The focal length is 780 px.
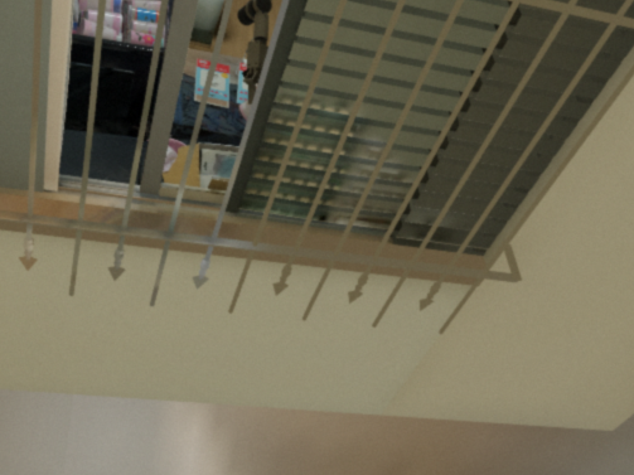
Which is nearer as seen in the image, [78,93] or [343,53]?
[343,53]

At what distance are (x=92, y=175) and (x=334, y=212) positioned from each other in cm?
70.7

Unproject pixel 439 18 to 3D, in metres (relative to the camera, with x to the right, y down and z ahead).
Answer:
(0.282, -0.506, 1.823)

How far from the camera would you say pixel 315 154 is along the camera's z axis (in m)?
2.108

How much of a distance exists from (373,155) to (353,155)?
0.055 m

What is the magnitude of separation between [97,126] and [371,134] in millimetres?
989

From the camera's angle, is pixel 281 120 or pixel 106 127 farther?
pixel 106 127

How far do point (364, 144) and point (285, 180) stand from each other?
9.66 inches

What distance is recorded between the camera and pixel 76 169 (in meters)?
2.223

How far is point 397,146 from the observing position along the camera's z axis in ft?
6.974

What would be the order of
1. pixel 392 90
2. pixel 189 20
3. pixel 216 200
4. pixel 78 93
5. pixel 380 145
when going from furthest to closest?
pixel 78 93 > pixel 216 200 > pixel 380 145 > pixel 392 90 > pixel 189 20

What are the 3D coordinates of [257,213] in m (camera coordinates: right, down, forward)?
(-0.173, -0.070, 2.275)

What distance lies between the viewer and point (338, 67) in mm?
1893

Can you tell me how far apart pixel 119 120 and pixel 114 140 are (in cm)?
23.0

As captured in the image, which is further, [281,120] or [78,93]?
[78,93]

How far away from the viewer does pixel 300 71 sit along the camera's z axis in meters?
1.891

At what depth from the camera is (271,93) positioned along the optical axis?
1.944m

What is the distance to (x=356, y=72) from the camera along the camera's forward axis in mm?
1938

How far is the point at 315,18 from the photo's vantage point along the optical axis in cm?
179.5

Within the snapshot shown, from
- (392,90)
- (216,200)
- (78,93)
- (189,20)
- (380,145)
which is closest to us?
(189,20)

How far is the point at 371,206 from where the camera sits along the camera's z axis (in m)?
2.281

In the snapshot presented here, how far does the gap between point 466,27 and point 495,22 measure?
67mm

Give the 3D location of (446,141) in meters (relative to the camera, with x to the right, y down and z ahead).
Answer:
(0.351, -0.259, 2.125)
